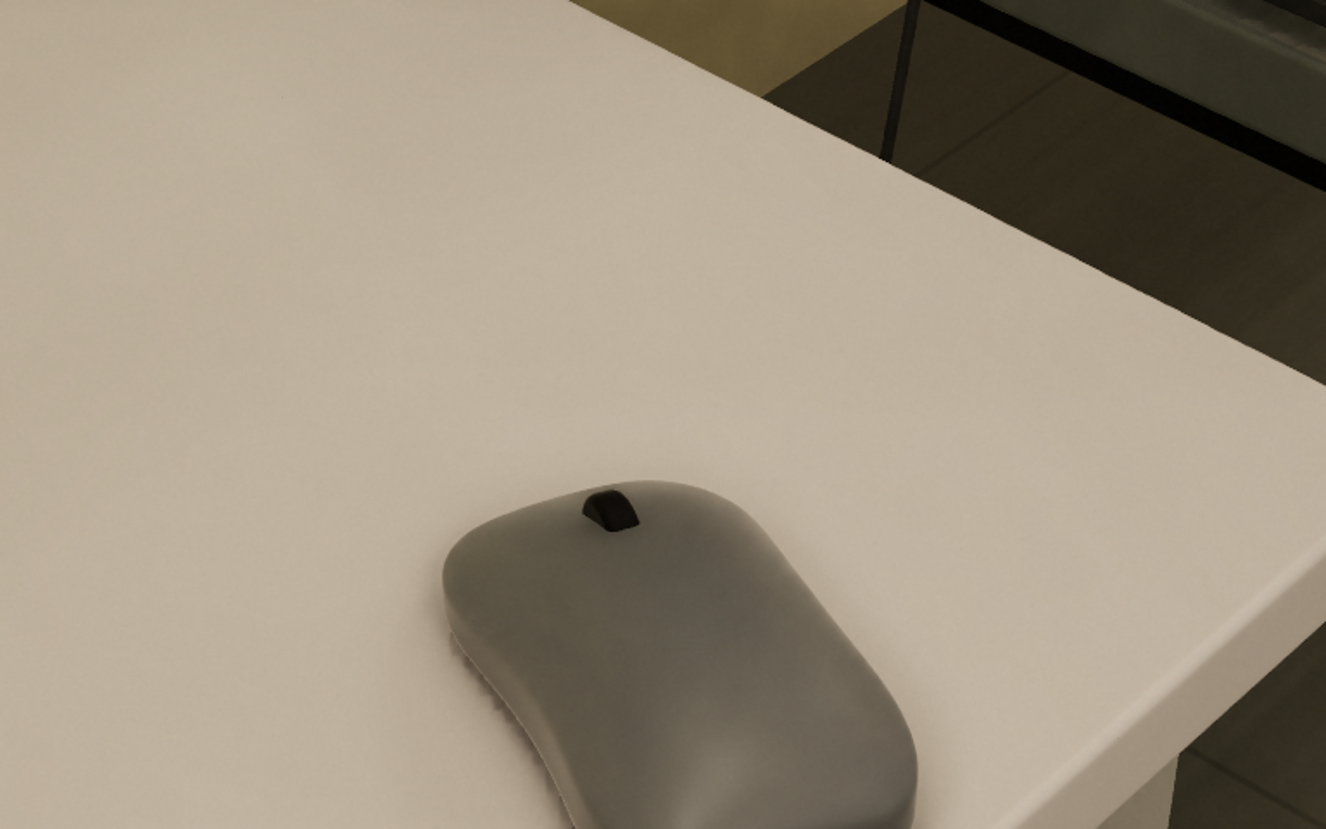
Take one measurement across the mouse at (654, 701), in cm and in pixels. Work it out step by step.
Actual size ≈ 6.0 cm
Edges: (548, 770), (816, 599)
Apparent size = √((816 - 548)² + (770 - 599)²) = 318 px
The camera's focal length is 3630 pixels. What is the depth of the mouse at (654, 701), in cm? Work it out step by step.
Depth = focal length × actual size / apparent size = 3630 × 6.0 / 318 = 68.5 cm
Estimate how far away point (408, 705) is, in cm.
71.2
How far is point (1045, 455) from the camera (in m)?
0.77
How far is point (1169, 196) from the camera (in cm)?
208.8
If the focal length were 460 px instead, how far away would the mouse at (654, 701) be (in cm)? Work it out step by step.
Depth = focal length × actual size / apparent size = 460 × 6.0 / 318 = 8.7 cm
